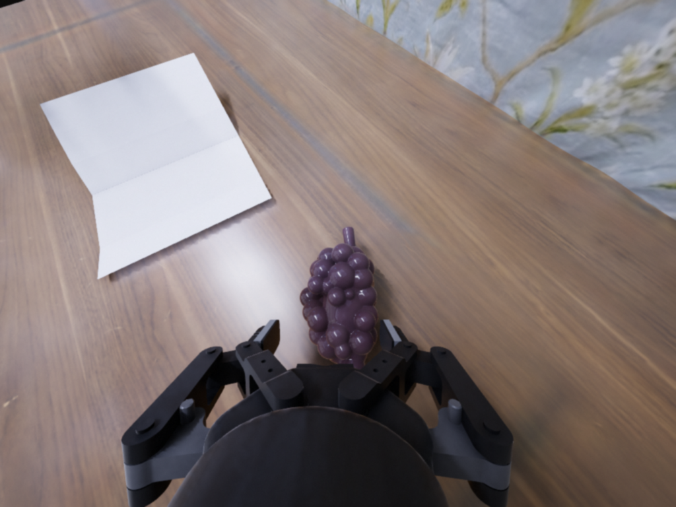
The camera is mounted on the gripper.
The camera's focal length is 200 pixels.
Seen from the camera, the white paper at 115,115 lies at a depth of twenty-nine centimetres.
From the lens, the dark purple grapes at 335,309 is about seventeen centimetres away.
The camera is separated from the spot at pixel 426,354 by thirteen centimetres.
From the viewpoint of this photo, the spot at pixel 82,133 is twenty-eight centimetres away.
